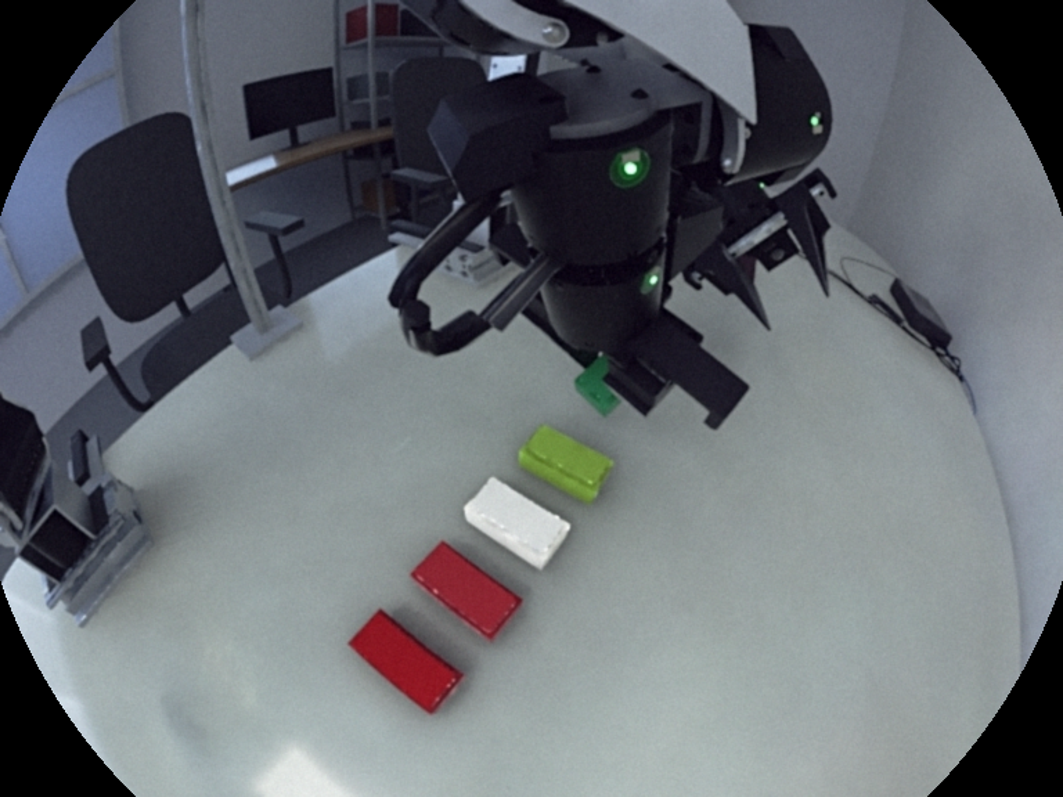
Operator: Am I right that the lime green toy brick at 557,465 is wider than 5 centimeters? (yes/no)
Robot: No.
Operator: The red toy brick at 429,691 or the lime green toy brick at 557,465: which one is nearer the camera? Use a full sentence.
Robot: Measured from the camera, the closer of the red toy brick at 429,691 and the lime green toy brick at 557,465 is the red toy brick.
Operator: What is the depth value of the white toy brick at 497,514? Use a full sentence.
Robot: From the lens, the white toy brick at 497,514 is about 24.0 centimeters away.
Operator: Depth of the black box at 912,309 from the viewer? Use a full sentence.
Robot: The depth at the black box at 912,309 is 57.3 centimeters.
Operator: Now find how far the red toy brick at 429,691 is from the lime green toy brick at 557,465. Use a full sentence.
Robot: The estimated distance from the red toy brick at 429,691 to the lime green toy brick at 557,465 is 17.1 centimeters.
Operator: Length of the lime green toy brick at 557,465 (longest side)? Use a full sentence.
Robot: The estimate for the length of the lime green toy brick at 557,465 is 6.3 centimeters.
